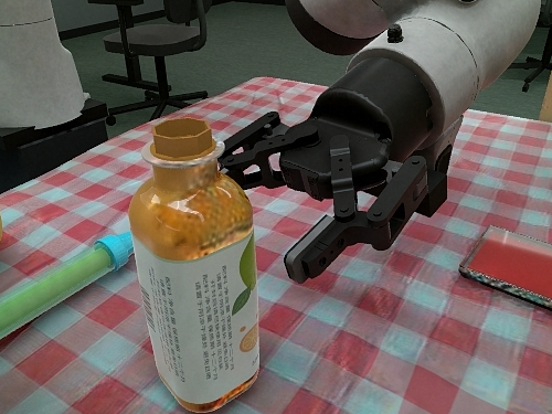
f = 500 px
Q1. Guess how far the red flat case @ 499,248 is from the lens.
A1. About 17.6 inches.

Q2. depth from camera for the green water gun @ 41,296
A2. Depth: 15.1 inches.

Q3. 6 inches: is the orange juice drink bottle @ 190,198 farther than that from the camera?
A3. Yes

